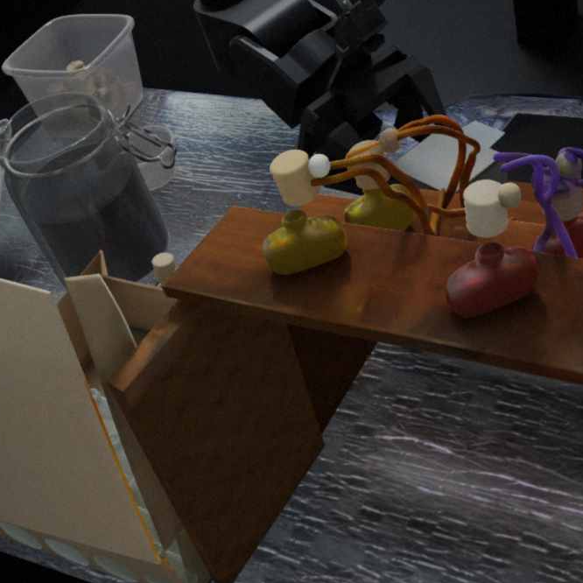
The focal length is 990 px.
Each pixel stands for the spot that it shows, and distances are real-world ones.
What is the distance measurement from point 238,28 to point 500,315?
423mm

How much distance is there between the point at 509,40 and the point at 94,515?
89.2 cm

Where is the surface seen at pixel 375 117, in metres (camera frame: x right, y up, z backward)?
(0.068, 0.140, -0.799)

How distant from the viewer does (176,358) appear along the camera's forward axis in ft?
1.72

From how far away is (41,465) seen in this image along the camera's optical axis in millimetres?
582

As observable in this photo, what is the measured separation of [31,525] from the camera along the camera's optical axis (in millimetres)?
636

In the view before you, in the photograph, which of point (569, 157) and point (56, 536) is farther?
point (56, 536)

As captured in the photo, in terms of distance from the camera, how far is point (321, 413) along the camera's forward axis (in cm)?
69.6

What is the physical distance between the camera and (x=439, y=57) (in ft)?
4.14

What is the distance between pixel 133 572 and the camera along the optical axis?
0.64 m

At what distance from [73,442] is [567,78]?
0.83 meters

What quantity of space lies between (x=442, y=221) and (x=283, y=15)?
0.918 ft

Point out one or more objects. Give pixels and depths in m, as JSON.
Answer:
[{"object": "red bottle", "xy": [508, 279], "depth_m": 0.438}, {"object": "purple cord", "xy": [519, 161], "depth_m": 0.427}, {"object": "large glass jar", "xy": [69, 185], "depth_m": 0.783}, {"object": "yellow bottle", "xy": [293, 254], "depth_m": 0.491}]

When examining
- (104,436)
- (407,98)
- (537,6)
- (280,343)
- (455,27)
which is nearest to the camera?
(104,436)

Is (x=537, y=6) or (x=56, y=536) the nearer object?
(x=56, y=536)

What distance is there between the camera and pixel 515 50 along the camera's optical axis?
1.23m

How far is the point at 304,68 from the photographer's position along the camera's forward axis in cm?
76.2

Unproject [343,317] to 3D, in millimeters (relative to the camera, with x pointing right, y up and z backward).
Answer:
(25, -12, -474)
